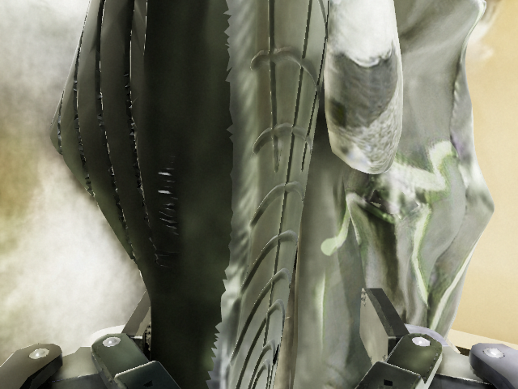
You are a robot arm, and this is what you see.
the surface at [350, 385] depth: 26 centimeters
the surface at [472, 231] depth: 32 centimeters
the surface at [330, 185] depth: 26 centimeters
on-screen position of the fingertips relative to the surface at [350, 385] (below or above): above
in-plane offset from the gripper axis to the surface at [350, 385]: 5 centimeters right, 8 centimeters down
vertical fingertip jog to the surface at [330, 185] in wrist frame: 3 centimeters up
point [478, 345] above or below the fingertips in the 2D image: below
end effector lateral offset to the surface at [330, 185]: 4 centimeters right
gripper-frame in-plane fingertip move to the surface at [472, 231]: 15 centimeters right; 1 centimeter down
